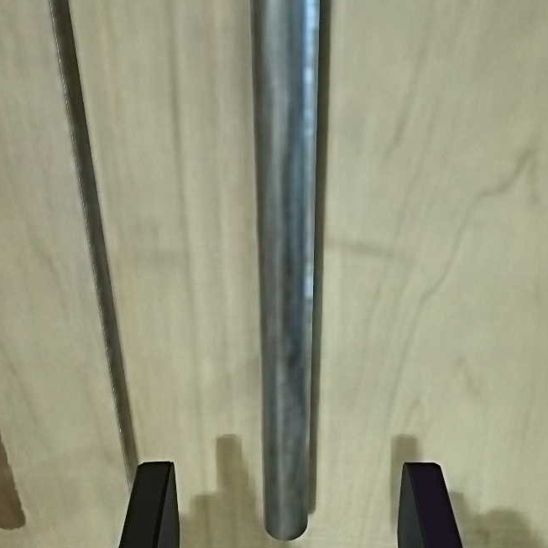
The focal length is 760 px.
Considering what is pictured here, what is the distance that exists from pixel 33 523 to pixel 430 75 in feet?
0.584

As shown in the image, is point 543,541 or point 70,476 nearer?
point 70,476

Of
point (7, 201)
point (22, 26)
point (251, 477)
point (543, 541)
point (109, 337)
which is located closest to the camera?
point (22, 26)

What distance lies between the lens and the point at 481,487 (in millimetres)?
237

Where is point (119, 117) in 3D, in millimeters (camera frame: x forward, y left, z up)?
(170, 34, 35)

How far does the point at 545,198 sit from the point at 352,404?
77 millimetres

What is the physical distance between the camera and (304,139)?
0.464 ft

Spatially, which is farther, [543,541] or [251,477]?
[543,541]

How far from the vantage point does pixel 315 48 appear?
0.135 m

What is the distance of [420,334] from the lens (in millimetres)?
204

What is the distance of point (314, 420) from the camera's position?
21.9 centimetres

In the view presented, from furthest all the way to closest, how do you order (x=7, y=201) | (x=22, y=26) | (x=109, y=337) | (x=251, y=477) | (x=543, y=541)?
(x=543, y=541) > (x=251, y=477) > (x=109, y=337) > (x=7, y=201) > (x=22, y=26)

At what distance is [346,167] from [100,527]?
142 millimetres

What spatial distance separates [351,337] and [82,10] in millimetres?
104

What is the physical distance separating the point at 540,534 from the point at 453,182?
0.137 metres

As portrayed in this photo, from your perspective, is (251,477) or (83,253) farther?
(251,477)

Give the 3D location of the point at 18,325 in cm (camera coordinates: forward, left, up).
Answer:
(19.6, 6.6, -1.3)

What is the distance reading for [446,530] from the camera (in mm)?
124

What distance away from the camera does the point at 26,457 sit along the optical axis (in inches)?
8.71

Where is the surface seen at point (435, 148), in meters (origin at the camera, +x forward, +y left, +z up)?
(0.176, -0.037, 0.029)

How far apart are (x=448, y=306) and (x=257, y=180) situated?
2.99 inches

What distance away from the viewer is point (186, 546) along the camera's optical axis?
0.809 ft

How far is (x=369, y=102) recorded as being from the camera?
17.0cm
